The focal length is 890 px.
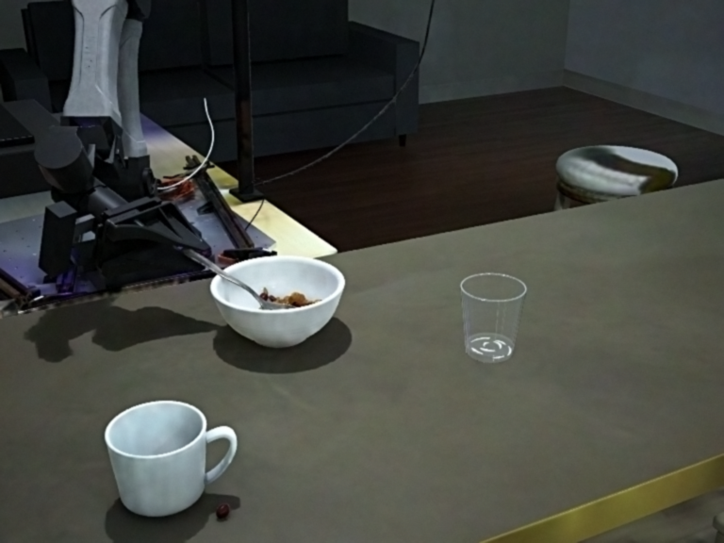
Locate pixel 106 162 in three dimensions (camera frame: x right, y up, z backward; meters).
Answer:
(-0.329, 0.140, -1.145)

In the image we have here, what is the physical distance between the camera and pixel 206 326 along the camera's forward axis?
1141 mm

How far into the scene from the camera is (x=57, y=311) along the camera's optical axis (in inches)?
46.53

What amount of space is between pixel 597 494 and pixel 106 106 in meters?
0.77

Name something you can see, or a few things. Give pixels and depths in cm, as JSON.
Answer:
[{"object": "white cup", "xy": [174, 461], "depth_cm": 77.1}, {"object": "spoon", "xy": [271, 304], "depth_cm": 110.6}, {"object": "clear cup", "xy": [498, 324], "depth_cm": 102.2}]

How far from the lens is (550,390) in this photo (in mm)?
996

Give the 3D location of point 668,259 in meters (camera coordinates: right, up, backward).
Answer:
(0.461, 0.018, -1.333)

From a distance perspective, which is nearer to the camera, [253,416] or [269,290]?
[253,416]

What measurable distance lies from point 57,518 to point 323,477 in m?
0.25

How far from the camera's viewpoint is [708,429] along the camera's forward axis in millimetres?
926

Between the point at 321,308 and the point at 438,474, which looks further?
the point at 321,308

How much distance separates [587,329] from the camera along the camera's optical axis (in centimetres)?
113.0

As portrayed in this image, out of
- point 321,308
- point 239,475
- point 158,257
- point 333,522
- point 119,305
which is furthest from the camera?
point 119,305

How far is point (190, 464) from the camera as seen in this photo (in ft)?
2.58

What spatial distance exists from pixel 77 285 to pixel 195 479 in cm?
67.2

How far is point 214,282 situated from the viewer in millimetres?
1090

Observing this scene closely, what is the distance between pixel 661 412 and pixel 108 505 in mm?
576

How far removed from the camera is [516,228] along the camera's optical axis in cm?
145.2
